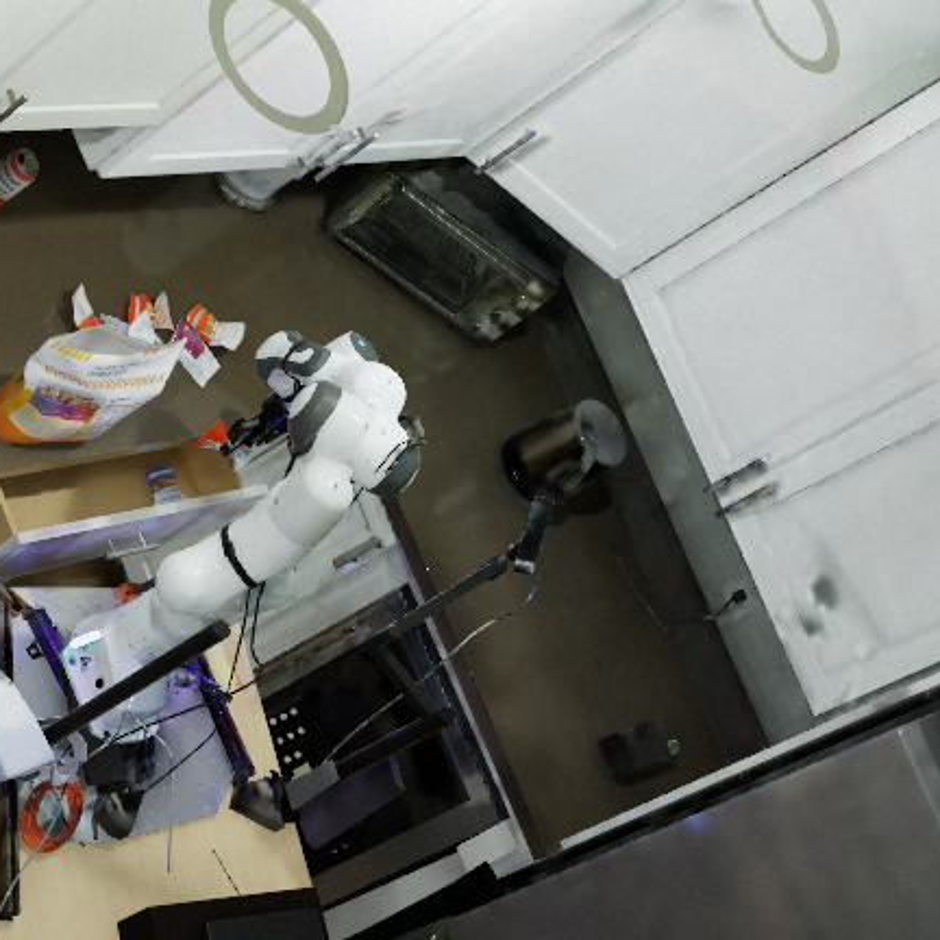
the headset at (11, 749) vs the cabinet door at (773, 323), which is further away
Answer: cabinet door
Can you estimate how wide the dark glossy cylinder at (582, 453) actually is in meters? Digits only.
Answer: 0.16
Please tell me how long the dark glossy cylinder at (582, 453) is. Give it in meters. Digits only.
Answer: 0.23
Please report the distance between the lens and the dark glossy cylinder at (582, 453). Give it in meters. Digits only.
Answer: 4.92
